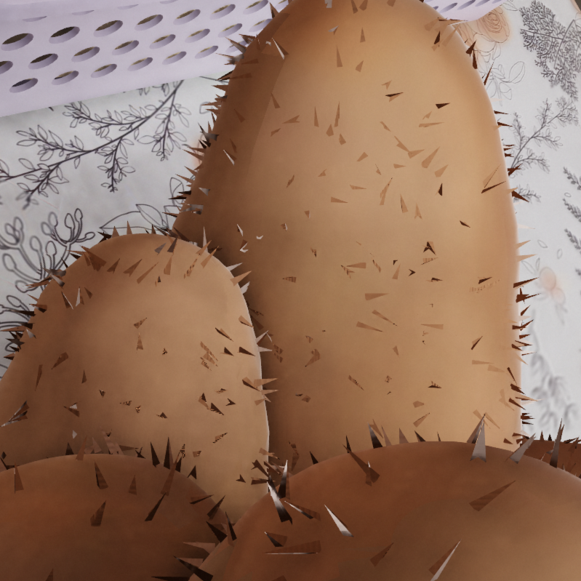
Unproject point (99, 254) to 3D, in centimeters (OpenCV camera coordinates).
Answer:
(-2.2, -0.4, 10.4)

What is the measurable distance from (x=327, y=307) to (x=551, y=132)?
403 mm

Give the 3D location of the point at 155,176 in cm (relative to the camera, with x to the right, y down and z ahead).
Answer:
(-4.8, -4.0, 31.9)

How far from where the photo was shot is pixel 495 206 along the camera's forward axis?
0.119 meters

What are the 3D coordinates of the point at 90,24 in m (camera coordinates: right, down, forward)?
(-0.055, -0.072, 0.247)

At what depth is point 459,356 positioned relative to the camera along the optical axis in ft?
0.379

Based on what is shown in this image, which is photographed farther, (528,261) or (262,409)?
(528,261)

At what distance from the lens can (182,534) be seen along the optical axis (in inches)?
2.66

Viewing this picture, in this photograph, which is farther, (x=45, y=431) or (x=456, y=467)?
(x=45, y=431)

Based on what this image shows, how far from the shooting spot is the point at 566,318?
436 millimetres

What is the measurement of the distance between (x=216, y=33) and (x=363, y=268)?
0.212 meters

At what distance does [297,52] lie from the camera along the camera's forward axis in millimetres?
114

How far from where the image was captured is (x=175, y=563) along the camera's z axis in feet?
0.215

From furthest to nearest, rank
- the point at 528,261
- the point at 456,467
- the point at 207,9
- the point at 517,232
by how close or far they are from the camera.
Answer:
1. the point at 528,261
2. the point at 207,9
3. the point at 517,232
4. the point at 456,467

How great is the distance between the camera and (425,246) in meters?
0.111

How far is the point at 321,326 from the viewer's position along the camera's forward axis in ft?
0.367

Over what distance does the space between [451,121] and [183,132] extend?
231 mm

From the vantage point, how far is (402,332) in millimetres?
113

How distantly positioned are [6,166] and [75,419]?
0.679 ft

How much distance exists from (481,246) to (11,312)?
18.9cm

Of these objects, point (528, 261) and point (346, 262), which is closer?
point (346, 262)

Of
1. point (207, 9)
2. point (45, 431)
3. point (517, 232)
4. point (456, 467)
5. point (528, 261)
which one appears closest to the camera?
point (456, 467)
